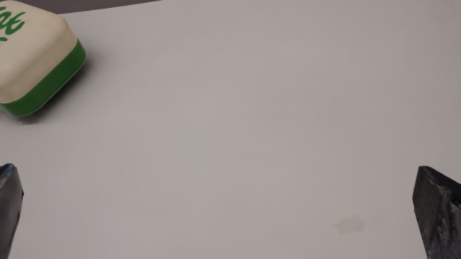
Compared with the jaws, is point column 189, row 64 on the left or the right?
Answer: Left
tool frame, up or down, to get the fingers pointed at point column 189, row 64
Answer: Down
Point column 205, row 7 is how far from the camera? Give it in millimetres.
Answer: 443 millimeters
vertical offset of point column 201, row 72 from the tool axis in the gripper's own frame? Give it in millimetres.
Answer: Down by 89 millimeters
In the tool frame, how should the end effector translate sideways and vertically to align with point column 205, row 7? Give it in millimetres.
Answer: Left by 20 millimeters / down by 57 millimeters
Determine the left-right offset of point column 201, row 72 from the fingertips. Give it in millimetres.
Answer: Left by 21 millimeters
